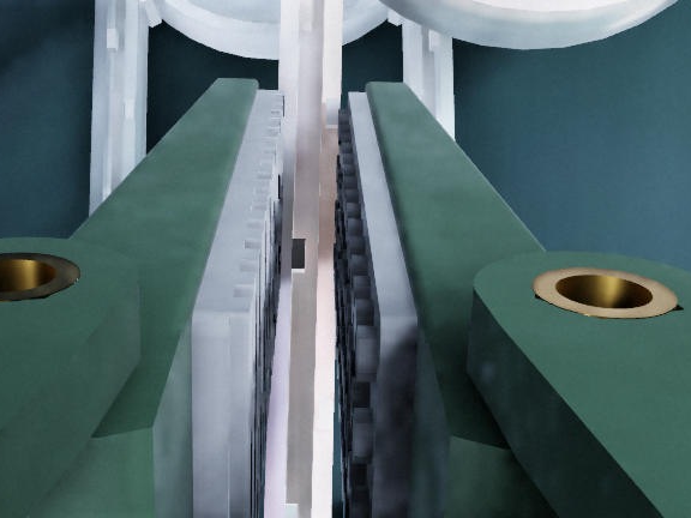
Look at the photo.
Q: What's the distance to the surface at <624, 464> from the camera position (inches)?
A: 1.3 in, roughly.
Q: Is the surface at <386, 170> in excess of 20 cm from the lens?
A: no
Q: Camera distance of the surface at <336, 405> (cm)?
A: 19.4 cm from the camera.
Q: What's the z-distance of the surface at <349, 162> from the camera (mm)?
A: About 97 mm from the camera.
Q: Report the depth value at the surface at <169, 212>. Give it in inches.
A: Around 2.8 in.
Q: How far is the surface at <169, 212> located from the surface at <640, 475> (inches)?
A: Close to 1.8 in.
